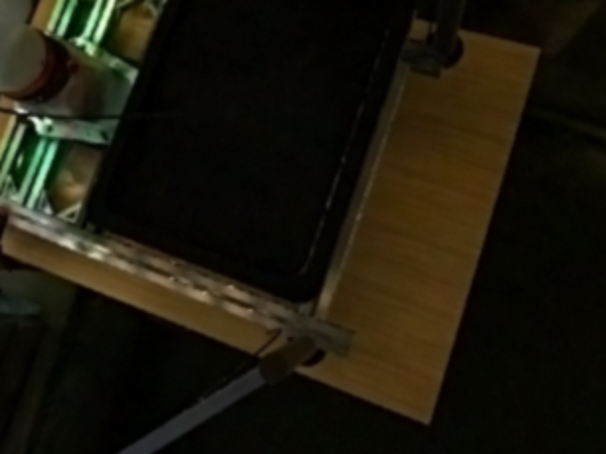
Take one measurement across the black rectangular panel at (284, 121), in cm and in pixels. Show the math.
Physical span ≈ 37.0 cm
Endpoints: (139, 69), (370, 152)
Span in the image = √((370 − 139)² + (152 − 69)²) = 245 px
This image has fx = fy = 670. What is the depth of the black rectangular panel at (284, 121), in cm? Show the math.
Depth = focal length × physical span / span in the image = 670 × 37.0 / 245 = 101.2 cm
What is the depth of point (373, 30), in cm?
95.5
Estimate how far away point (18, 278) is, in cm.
204.5
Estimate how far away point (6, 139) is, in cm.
120.9
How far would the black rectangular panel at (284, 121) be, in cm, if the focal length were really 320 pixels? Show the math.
Depth = focal length × physical span / span in the image = 320 × 37.0 / 245 = 48.3 cm
